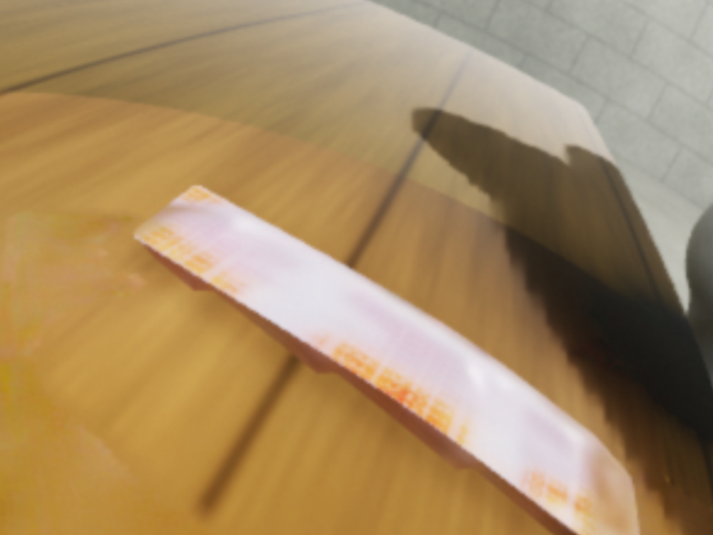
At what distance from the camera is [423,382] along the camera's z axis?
0.135 meters

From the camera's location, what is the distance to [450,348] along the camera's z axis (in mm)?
151

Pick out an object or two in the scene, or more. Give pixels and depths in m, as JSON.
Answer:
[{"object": "long pink packet", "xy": [335, 304], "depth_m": 0.147}]

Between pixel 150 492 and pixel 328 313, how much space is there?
6.2 centimetres

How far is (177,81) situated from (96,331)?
0.164m

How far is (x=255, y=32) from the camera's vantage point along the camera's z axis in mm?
370

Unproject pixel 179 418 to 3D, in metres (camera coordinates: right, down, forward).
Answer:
(-0.034, 0.030, 0.111)

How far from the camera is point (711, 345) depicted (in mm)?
436

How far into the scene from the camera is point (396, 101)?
0.355m

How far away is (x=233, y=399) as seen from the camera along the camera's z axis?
12.1cm

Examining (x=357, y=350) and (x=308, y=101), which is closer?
(x=357, y=350)

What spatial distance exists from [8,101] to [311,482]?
0.548 feet

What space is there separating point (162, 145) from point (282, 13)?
1.001 feet

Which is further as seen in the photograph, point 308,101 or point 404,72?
point 404,72

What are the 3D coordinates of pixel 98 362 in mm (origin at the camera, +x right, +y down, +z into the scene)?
(-52, 19, 113)

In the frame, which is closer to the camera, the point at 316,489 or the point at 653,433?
the point at 316,489

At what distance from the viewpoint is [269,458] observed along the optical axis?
11.3 centimetres

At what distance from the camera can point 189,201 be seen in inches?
6.37
